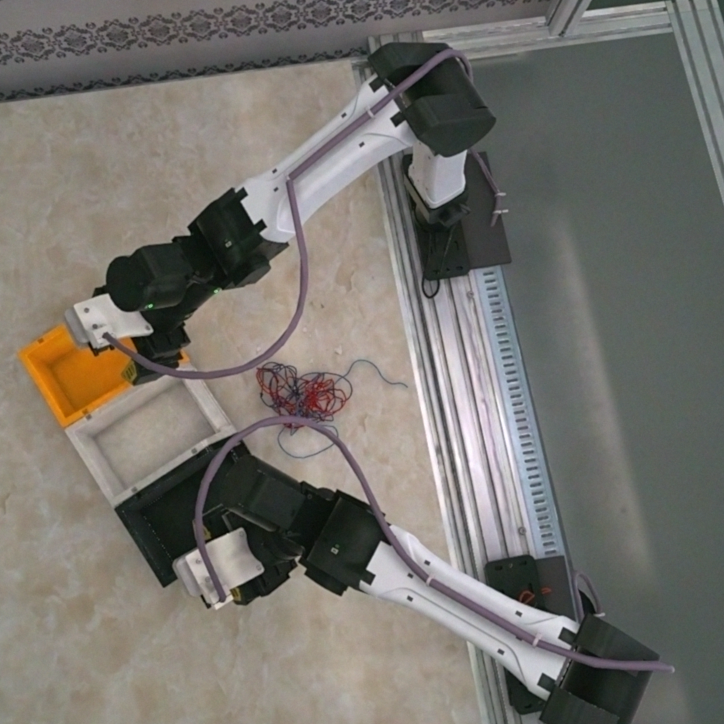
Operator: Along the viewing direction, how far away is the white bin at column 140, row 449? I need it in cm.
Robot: 101
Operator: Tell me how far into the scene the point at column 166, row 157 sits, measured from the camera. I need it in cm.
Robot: 109
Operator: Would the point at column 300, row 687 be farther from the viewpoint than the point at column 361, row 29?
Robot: No.
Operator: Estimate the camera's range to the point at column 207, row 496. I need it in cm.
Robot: 101
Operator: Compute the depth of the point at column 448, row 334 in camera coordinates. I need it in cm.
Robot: 107
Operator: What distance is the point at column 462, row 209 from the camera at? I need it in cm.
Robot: 97
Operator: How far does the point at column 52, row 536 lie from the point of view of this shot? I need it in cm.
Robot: 98
